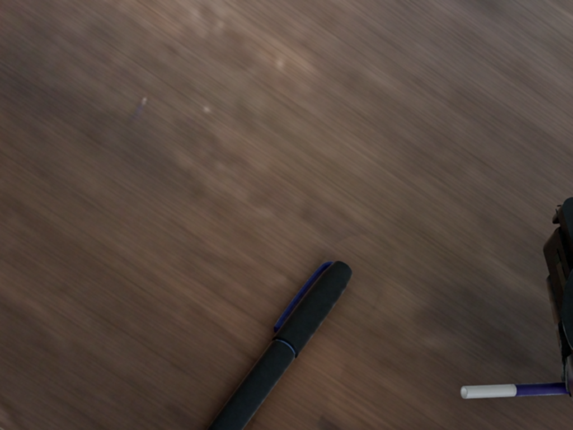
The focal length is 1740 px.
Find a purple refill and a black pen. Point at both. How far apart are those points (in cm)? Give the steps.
Purple refill: at (546, 387), depth ≈ 77.4 cm
Black pen: at (233, 412), depth ≈ 73.8 cm
Gap across the image ≈ 13.9 cm
Depth gap = 77.4 − 73.8 = 3.6 cm
Distance = √(gap across the image² + depth gap²) = √(13.9² + 3.6²) = 14.4 cm
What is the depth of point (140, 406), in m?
0.73
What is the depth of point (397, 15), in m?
0.89
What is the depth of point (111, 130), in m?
0.78
